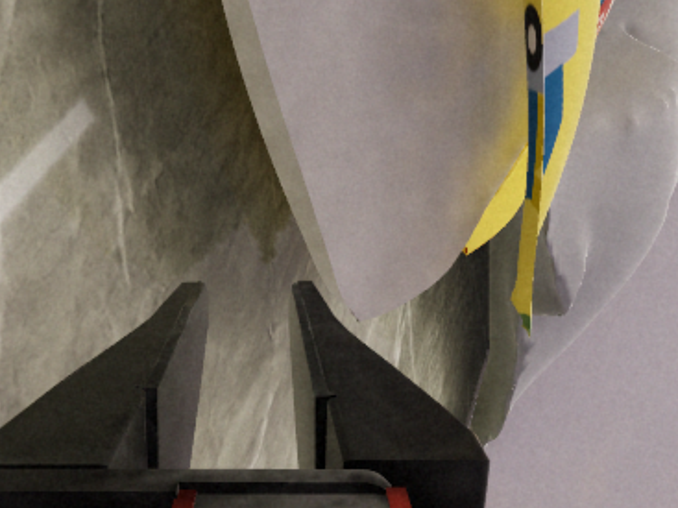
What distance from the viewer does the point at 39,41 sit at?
0.168 m

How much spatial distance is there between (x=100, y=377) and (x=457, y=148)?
147 millimetres

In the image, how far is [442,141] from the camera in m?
0.222

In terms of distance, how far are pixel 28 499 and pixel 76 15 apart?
0.437ft

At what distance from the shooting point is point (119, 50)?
0.635 ft

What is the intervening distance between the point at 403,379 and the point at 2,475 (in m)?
0.065

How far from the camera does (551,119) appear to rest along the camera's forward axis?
22.4 cm

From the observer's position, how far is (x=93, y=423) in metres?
0.103

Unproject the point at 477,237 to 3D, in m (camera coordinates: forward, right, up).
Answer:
(0.346, 0.066, 0.008)

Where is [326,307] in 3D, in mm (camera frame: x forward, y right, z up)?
(152, -3, -12)

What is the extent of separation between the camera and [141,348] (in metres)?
0.128

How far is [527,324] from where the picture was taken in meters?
0.275

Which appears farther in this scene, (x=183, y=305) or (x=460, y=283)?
(x=460, y=283)

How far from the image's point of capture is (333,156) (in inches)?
7.95

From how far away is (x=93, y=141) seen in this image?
18.8 cm

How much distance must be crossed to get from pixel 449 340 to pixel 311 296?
1.503ft

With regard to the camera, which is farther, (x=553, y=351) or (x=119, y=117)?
(x=553, y=351)

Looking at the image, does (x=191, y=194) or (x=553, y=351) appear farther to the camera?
(x=553, y=351)

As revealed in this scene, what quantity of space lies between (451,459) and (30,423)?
63mm

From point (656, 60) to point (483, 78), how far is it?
406 millimetres

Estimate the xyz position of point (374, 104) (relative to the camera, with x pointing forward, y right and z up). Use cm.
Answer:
(19.8, 0.9, 4.2)

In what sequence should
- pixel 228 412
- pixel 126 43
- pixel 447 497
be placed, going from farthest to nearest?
1. pixel 228 412
2. pixel 126 43
3. pixel 447 497

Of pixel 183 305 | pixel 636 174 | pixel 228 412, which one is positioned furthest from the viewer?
pixel 636 174
